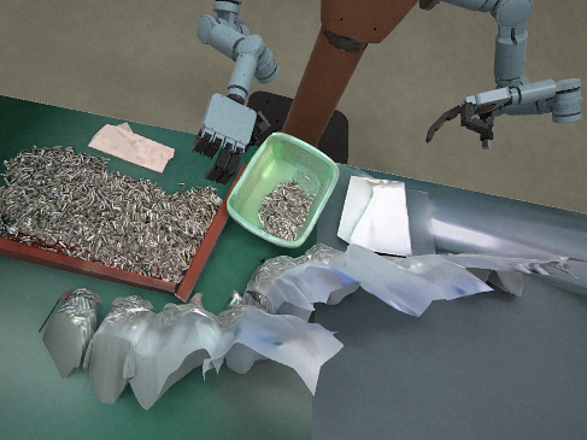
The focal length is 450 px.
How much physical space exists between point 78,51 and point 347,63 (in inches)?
58.56

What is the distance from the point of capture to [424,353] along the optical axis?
3.660 feet

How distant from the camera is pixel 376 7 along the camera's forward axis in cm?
122.6

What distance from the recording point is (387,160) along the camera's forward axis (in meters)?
2.391

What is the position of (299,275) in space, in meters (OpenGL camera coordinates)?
(0.012, -0.112, -0.904)

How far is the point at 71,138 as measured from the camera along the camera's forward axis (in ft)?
3.717

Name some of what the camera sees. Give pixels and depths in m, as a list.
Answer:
- whitish folded sheet [125,146]: 1.158 m
- green perforated basket [281,159]: 1.268 m
- red brown rail [50,258]: 0.940 m

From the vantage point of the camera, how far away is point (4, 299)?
0.918 m

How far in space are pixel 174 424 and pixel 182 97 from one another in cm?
171.1

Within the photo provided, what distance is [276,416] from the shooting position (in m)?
0.955

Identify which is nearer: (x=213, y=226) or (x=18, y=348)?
(x=18, y=348)

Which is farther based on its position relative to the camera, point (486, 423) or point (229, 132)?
point (486, 423)

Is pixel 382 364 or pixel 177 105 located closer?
pixel 382 364

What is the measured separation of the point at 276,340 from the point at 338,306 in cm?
32.4

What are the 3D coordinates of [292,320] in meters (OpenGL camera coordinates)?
(-0.003, -0.194, -0.868)

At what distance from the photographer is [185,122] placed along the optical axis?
2.162m

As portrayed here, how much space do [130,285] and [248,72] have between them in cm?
54.6

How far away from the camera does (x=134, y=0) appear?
2.453m
